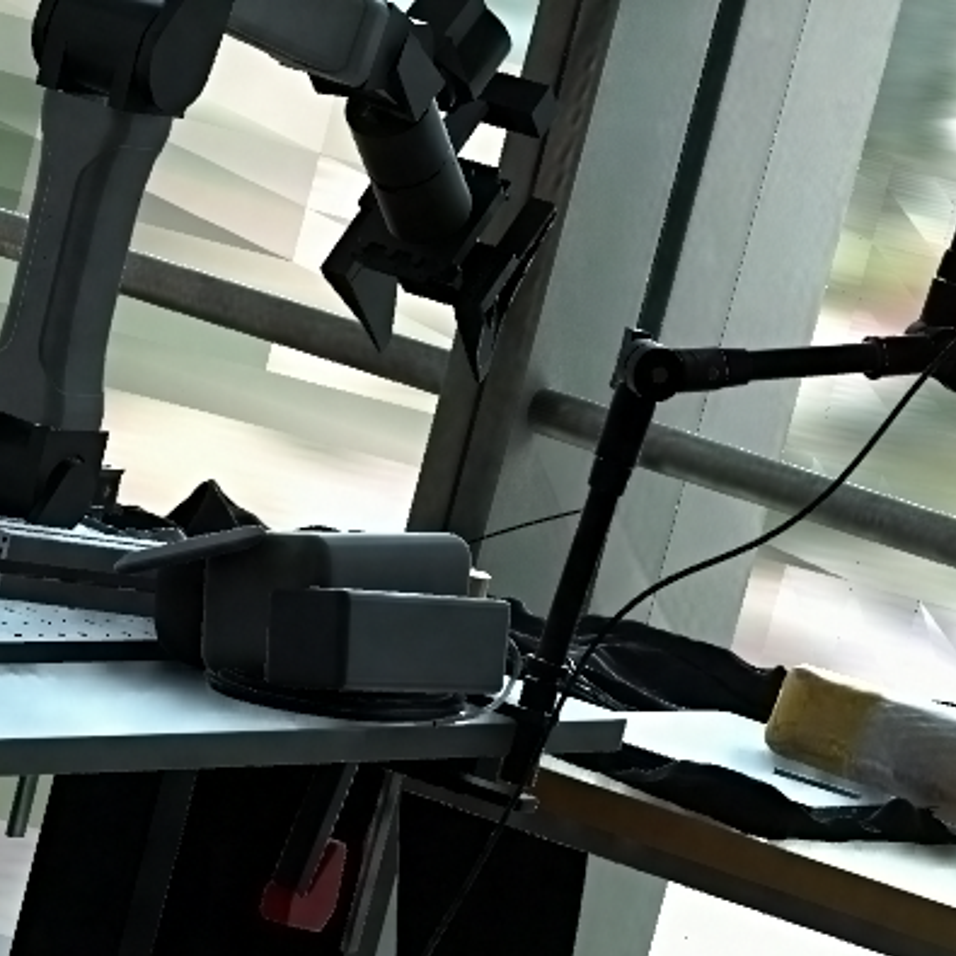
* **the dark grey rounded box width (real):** 0.3 feet
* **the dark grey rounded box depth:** 12.8 feet
